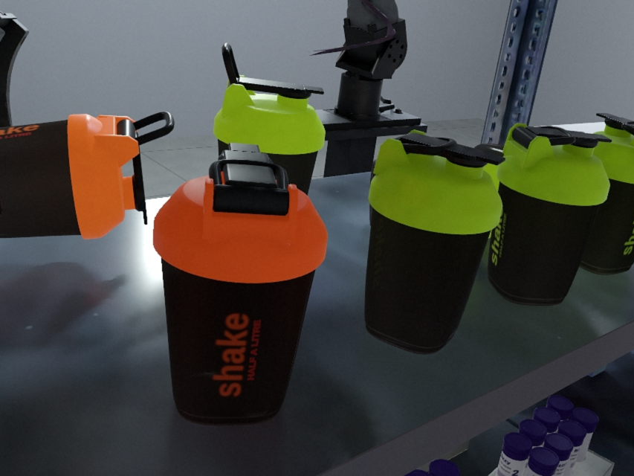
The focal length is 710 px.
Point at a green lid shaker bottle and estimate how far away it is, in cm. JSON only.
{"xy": [435, 282], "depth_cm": 44.5}
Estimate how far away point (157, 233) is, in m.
0.339
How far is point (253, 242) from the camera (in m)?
0.325
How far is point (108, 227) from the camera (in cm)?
49.1
